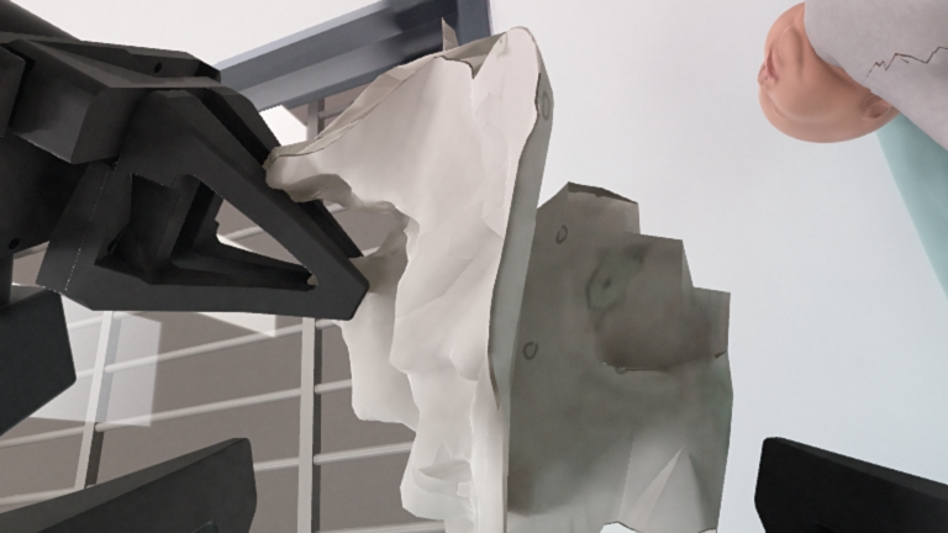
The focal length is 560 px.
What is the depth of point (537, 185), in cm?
9.6
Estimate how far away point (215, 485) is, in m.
0.09
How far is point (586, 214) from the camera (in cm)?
18.5
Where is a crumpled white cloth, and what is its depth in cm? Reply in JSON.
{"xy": [515, 301], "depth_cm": 7.4}
